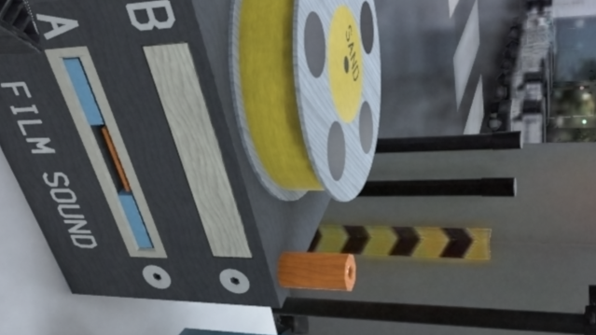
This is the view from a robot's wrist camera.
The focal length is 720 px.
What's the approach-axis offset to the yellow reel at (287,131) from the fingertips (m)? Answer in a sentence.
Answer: Along where the gripper points, the separation between its tips and the yellow reel is 0.21 metres.
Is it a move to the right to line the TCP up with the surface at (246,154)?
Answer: yes
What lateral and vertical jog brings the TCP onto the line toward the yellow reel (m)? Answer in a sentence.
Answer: In the wrist camera view, aligning the jaws with the yellow reel takes a move of 0.05 metres right and 0.05 metres up.
